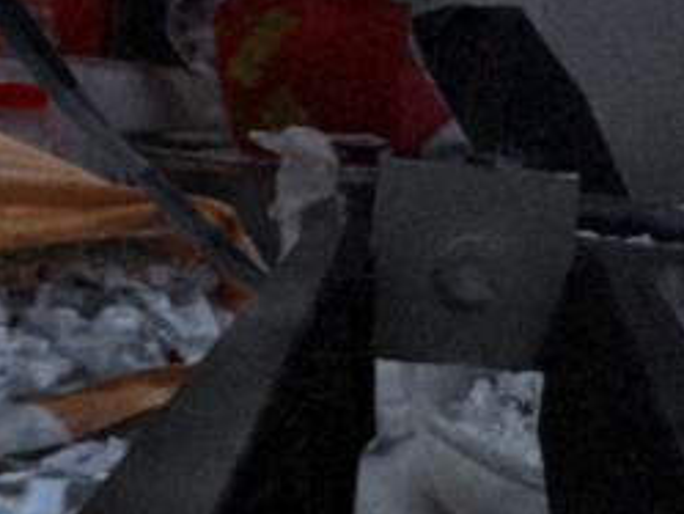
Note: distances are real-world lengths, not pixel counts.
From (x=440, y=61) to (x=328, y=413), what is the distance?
106.0 cm

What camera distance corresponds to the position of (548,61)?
1.039 meters

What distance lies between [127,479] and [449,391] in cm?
35.6

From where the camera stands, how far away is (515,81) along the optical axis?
1051 mm

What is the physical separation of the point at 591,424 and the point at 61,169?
0.493 m

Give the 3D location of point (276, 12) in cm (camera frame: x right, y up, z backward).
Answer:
(-4.9, 19.0, -67.5)

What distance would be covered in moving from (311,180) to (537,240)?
506 millimetres

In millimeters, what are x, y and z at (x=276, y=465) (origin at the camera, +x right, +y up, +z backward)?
(-3, -11, -44)

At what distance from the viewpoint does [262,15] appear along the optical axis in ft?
2.229

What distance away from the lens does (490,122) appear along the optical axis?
1.073 metres

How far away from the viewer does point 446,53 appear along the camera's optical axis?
1.063 meters

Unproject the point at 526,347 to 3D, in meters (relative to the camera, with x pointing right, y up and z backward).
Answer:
(0.016, -0.008, -0.073)

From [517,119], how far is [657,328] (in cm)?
104.2

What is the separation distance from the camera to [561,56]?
52.14 inches

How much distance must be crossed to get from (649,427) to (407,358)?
0.097ft

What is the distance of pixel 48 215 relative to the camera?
1.346ft

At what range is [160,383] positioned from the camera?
1.155 feet

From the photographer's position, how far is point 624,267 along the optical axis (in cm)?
7.2
